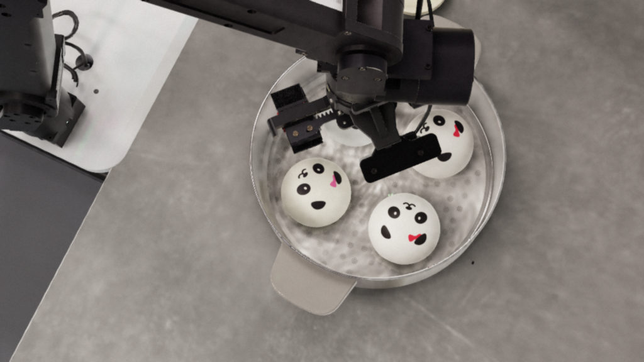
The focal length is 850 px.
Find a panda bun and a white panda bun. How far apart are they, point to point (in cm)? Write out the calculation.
Panda bun: pixel (309, 191), depth ≈ 81.5 cm
White panda bun: pixel (406, 234), depth ≈ 79.8 cm
Gap in the image plane ≈ 10.1 cm
Depth gap = 81.5 − 79.8 = 1.7 cm
Distance = √(gap in the image plane² + depth gap²) = √(10.1² + 1.7²) = 10.2 cm
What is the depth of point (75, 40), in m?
0.912
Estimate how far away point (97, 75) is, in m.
0.903
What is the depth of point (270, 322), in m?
0.838
